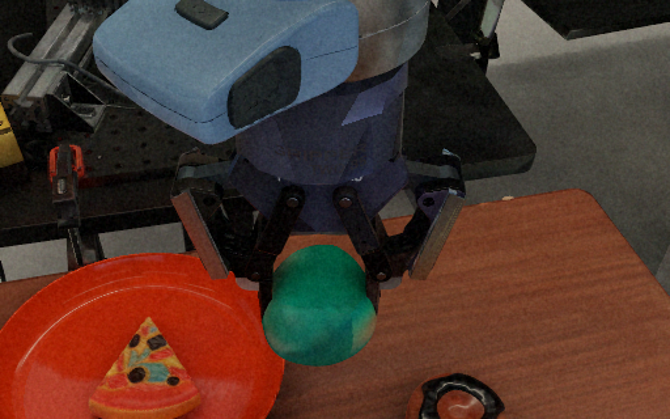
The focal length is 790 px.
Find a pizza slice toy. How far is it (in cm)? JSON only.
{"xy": [149, 390], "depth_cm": 47.3}
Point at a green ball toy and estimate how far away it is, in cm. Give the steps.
Position in the image: (330, 331)
Endpoints: (297, 250), (333, 363)
Size in the image = sqrt((333 - 297)^2 + (363 - 250)^2) = 119 px
True size ≈ 6.4 cm
Depth = focal length * true size / size in the image = 790 * 6.4 / 119 = 42.5 cm
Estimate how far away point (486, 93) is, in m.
0.84
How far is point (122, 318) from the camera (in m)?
0.53
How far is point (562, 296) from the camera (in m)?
0.57
